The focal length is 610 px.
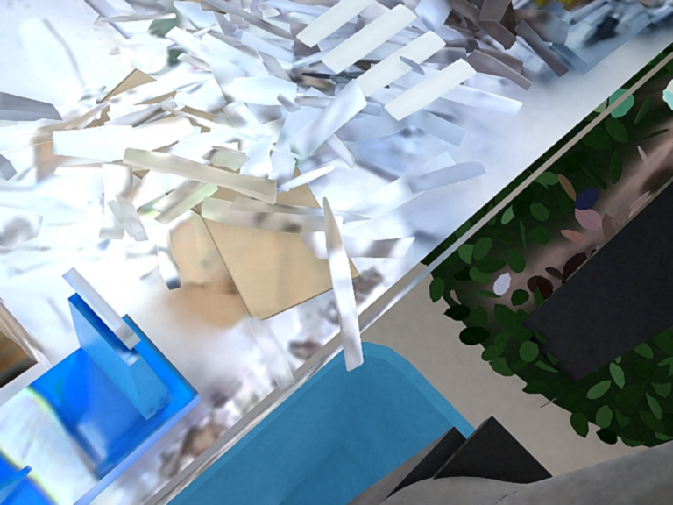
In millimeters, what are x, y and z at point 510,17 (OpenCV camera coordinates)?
(132, -178, 466)

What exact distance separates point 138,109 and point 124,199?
7.4cm

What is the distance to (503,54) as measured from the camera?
473 mm

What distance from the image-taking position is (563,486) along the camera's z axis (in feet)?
0.485

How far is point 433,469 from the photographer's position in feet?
1.120

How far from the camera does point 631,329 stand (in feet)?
3.022

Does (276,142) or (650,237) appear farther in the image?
(650,237)

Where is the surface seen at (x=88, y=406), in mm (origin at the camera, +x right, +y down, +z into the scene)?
(-123, 76, 304)

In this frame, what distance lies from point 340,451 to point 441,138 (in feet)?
2.556

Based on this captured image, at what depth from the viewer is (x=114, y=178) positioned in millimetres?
382

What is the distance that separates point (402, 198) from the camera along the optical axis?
405 millimetres

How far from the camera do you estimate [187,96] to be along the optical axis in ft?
1.399

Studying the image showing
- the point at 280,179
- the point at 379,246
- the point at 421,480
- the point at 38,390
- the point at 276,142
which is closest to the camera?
the point at 38,390

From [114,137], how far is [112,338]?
0.192 meters

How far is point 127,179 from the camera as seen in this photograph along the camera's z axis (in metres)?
0.384

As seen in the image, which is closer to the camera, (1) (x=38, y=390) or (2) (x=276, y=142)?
(1) (x=38, y=390)

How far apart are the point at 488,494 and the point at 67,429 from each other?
0.651 ft

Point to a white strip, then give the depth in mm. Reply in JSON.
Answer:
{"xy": [428, 47], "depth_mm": 436}
